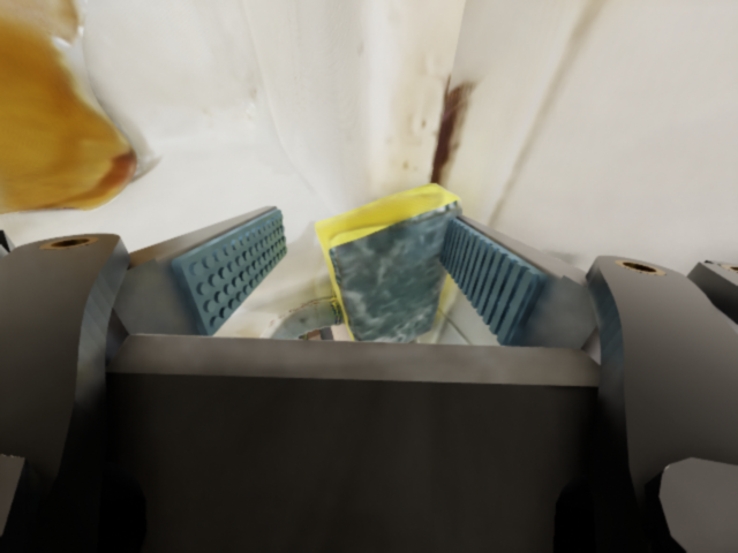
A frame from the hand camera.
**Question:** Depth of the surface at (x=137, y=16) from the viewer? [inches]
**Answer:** Depth: 7.6 in.

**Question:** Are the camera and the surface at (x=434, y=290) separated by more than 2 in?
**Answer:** yes

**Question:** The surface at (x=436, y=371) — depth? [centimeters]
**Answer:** About 2.3 cm.

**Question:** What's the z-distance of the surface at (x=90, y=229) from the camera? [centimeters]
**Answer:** Somewhere near 17.2 cm.

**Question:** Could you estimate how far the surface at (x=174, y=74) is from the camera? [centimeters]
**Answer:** About 22.2 cm.

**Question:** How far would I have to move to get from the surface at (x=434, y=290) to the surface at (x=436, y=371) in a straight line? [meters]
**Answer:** approx 0.119 m

